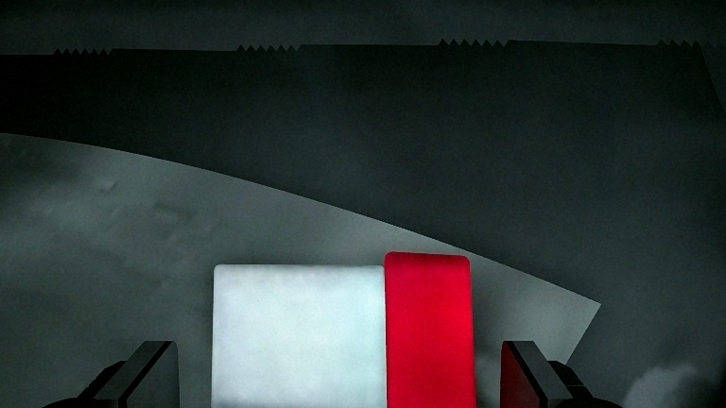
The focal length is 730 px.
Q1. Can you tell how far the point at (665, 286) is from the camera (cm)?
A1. 20.1

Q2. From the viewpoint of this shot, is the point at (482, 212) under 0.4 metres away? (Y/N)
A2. Y

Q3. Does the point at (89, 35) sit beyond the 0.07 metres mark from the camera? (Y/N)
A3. Y

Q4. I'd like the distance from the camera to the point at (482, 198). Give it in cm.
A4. 20.7

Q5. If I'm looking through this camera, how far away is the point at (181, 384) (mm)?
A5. 191

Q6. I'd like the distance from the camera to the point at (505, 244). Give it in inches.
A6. 8.1

